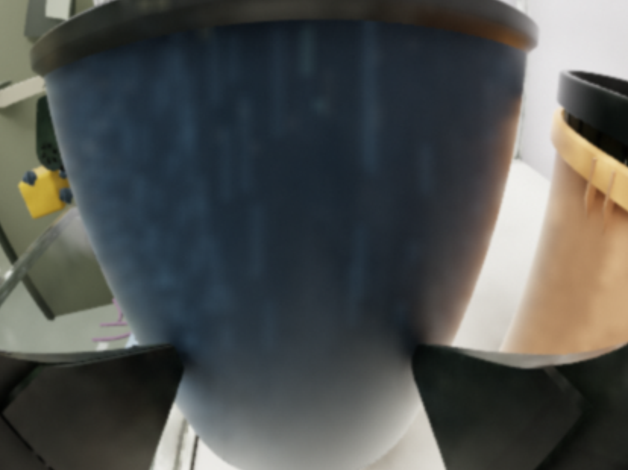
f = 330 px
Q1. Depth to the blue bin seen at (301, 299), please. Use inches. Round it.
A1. 3 inches.

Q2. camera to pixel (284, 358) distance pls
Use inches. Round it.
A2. 4 inches.

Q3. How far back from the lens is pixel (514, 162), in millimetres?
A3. 735 millimetres.

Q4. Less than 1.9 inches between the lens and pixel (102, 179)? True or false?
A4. False.

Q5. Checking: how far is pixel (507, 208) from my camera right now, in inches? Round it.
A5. 22 inches.

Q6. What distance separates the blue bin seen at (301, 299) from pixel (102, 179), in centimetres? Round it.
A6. 6 centimetres.

